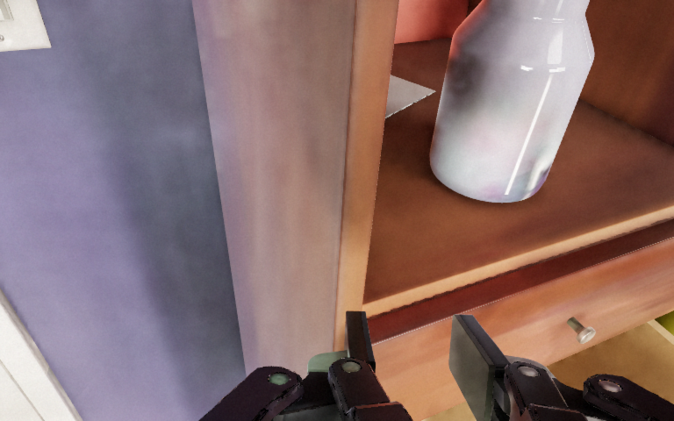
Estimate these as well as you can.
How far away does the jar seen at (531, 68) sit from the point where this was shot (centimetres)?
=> ~25.9 cm
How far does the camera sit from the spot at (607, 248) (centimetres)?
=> ~30.6 cm
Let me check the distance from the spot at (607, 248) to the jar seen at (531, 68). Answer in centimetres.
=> ~13.8 cm
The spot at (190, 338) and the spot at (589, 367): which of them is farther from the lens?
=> the spot at (190, 338)
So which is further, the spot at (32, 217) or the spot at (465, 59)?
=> the spot at (32, 217)
